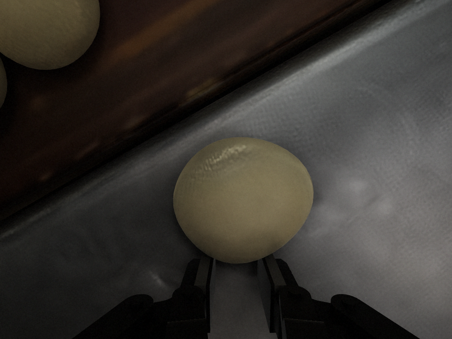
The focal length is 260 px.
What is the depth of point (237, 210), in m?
0.103
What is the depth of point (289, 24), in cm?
14.0
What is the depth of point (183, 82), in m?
0.143
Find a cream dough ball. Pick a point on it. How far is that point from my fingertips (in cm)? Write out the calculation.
Where the fingertips would meet: at (237, 271), depth ≈ 13.9 cm
Cream dough ball: at (220, 207), depth ≈ 10.4 cm
Forward = object depth - fingertip depth = 10.4 - 13.9 = -3.5 cm
Right of the fingertips ≈ -0.8 cm
Down from the fingertips ≈ -4.0 cm
Straight-line distance = √(forward² + right² + down²) = √((-3.5)² + (-0.8)² + (-4.0)²) = 5.4 cm
